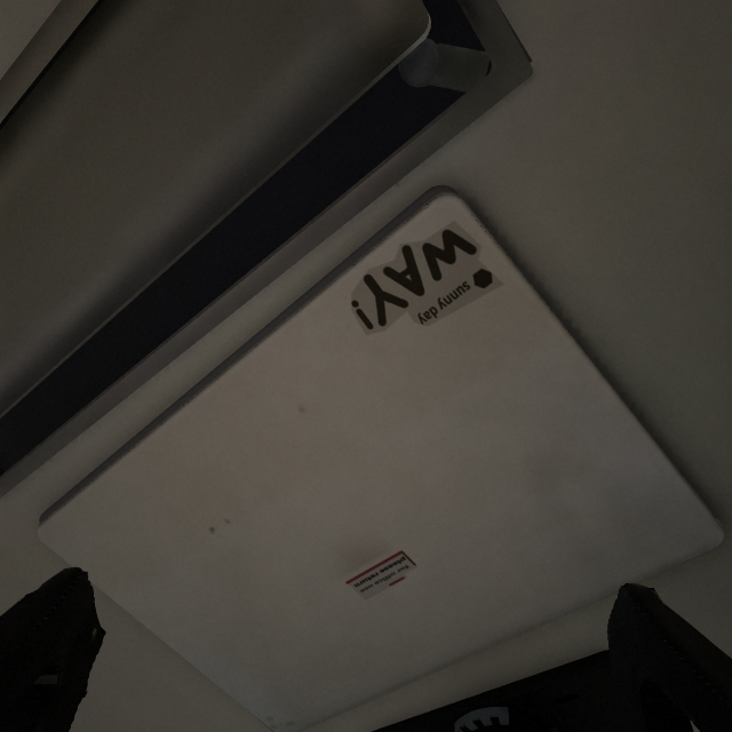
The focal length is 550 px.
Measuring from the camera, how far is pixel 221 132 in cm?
20.0

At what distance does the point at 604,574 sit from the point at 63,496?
1.021 ft

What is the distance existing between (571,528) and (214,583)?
0.685 ft

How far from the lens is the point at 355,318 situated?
246mm

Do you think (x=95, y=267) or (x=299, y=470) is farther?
(x=299, y=470)

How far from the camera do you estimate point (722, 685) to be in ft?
0.232

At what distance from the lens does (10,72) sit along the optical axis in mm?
235

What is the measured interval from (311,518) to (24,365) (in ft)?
0.521

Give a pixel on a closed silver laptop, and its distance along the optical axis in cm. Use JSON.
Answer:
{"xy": [474, 466], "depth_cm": 27.0}

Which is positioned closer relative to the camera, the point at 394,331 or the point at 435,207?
the point at 435,207

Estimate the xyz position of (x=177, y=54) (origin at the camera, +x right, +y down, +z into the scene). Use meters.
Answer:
(-0.071, -0.118, 0.206)

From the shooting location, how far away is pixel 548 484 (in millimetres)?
268

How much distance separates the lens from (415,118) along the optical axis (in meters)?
0.312

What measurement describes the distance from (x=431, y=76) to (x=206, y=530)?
0.259 metres

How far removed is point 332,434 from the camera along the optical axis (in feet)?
0.898

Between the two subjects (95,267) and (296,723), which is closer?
(95,267)

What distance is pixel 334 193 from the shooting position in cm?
33.6

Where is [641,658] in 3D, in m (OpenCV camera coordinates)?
(0.044, 0.046, 0.087)
